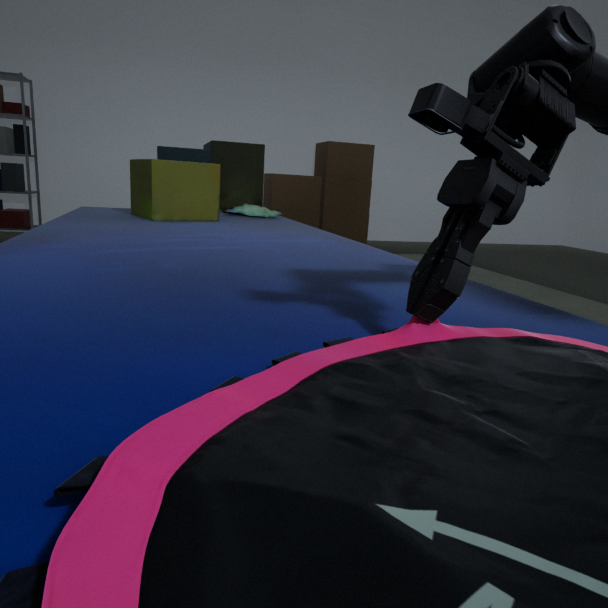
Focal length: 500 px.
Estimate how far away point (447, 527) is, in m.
0.265
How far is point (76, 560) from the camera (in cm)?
21.0
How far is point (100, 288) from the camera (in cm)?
80.3
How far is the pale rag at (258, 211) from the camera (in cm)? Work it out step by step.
Actual size ~ 26.1 cm
Edge pixels: (230, 208), (281, 214)
Size in pixels = sqrt((281 - 230)**2 + (214 - 208)**2) = 51 px
Depth = focal length * actual size / size in pixels = 500 * 26.1 / 51 = 255.9 cm
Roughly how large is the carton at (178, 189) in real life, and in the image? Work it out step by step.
Actual size ~ 39.9 cm
Edge pixels: (130, 189), (219, 190)
Size in pixels = sqrt((219 - 130)**2 + (190 - 189)**2) = 89 px
